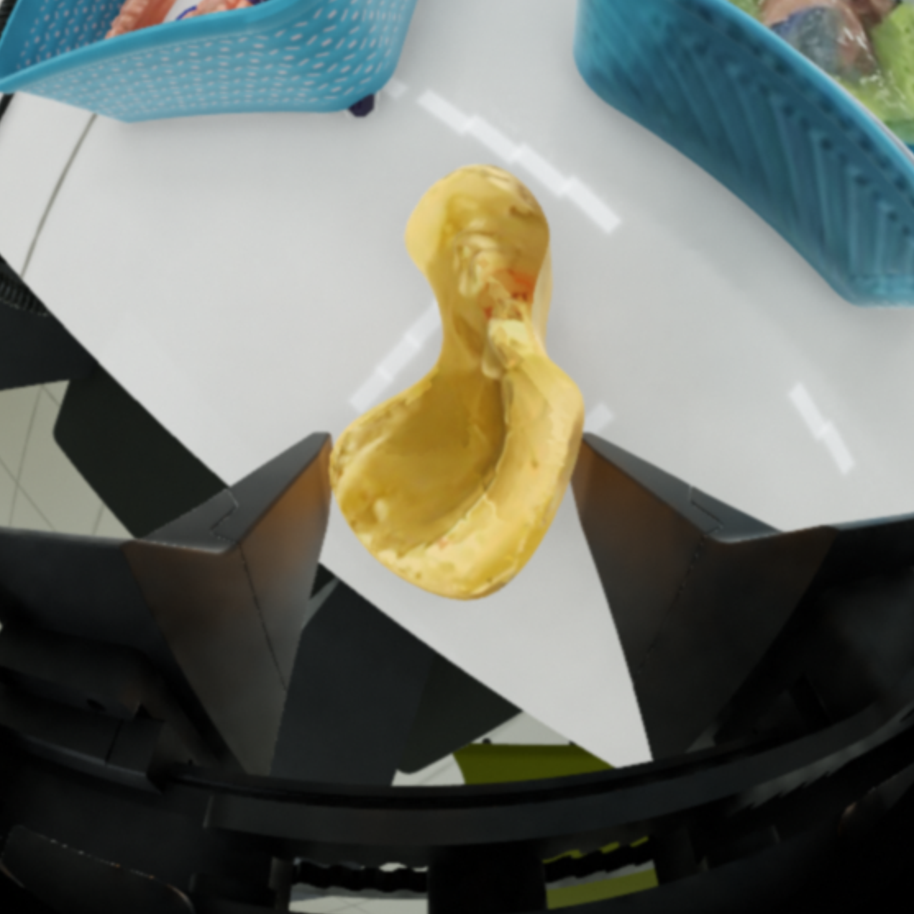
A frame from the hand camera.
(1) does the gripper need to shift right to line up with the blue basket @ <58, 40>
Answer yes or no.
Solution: No.
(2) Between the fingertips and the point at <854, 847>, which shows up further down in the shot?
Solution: The point at <854, 847>.
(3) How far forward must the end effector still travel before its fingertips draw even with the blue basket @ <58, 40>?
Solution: 7.7 cm.
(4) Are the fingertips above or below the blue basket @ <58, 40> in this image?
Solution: Below.
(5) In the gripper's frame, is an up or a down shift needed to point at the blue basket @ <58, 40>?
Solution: Up.
